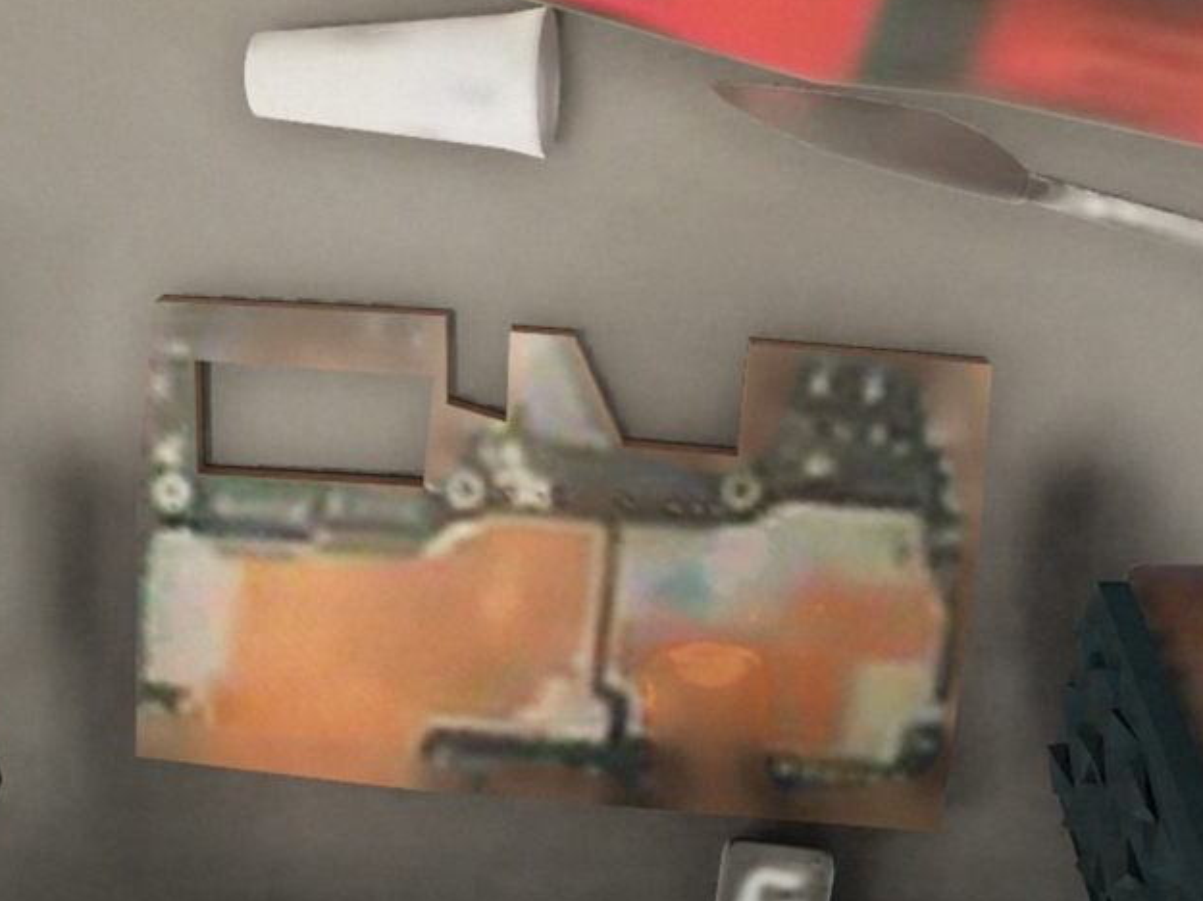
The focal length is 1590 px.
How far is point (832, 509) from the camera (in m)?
0.127
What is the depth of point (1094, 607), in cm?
10.1
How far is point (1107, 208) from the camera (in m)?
0.121
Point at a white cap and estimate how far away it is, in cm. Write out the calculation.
Pixel: (476, 89)
Opposite edges: (244, 81), (559, 81)
Size in pixels = 559 - 244 = 315 px
Physical size ≈ 2.3 cm
Distance from the camera = focal length * physical size / size in pixels = 1590 * 2.3 / 315 = 11.6 cm
